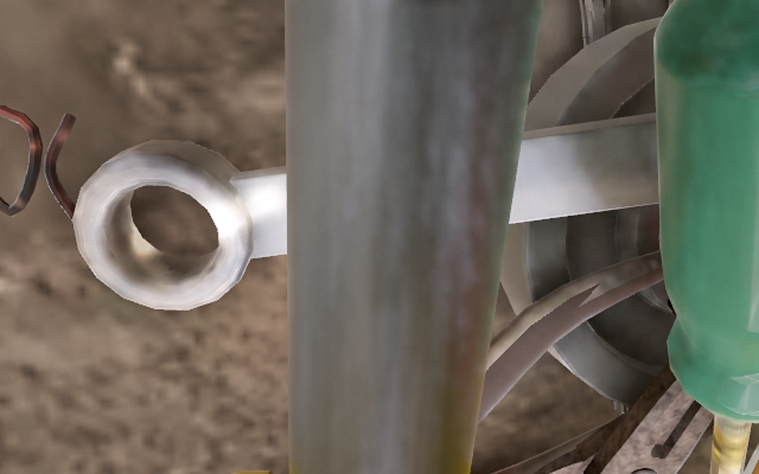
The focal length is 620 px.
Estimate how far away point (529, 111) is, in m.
0.187
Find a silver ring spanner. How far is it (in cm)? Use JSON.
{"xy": [129, 266], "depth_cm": 15.8}
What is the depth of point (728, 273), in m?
0.101
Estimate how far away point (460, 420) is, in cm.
6.8
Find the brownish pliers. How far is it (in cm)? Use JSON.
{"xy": [576, 299], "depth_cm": 16.2}
